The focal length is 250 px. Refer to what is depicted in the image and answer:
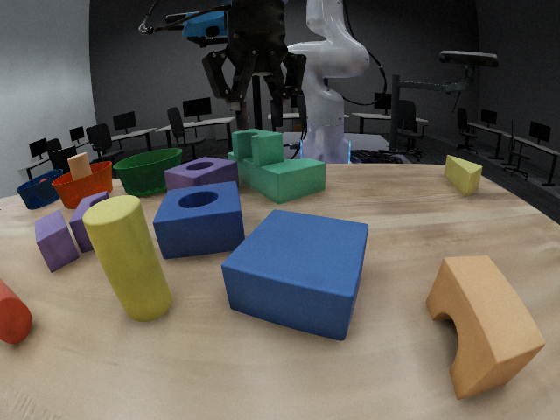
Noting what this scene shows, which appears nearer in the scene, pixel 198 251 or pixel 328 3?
pixel 198 251

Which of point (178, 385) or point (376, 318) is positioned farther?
point (376, 318)

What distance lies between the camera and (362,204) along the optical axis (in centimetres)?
28.5

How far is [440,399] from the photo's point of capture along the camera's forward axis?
8.0 cm

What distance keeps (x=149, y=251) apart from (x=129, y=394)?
8.4cm

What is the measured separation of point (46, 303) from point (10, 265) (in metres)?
0.140

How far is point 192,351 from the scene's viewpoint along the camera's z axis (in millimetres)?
120

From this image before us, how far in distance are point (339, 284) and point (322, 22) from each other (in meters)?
0.697

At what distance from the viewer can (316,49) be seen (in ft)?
1.837

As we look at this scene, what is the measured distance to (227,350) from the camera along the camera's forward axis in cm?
12.2

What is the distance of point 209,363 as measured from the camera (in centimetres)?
11.3

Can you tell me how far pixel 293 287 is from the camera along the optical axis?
11.9cm

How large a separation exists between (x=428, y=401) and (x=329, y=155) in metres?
0.658

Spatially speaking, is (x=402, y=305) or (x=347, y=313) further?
(x=402, y=305)

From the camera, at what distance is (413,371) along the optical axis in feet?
0.324

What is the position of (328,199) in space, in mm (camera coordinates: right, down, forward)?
(60, -14, 302)

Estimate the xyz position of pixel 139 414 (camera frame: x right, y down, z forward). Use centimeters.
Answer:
(-7.0, 10.2, 7.9)
